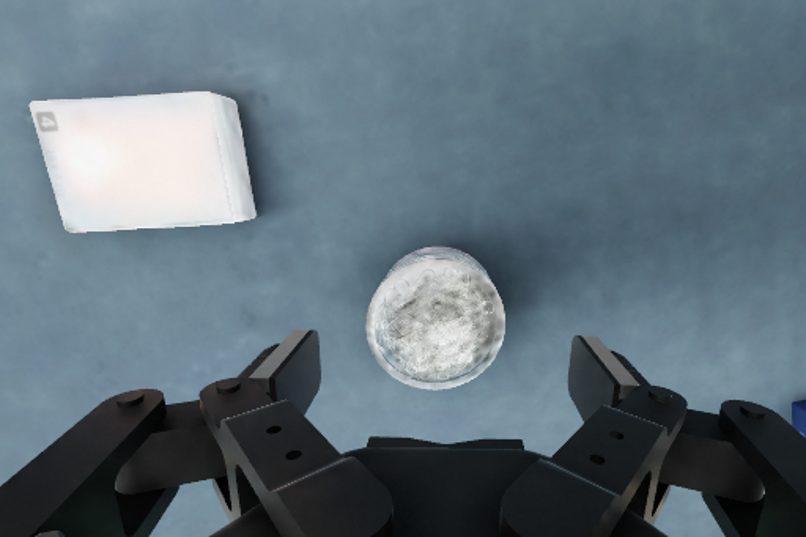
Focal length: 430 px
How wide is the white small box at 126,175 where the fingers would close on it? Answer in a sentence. It measures about 52mm.
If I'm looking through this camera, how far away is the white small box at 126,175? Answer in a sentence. It's about 179mm away.
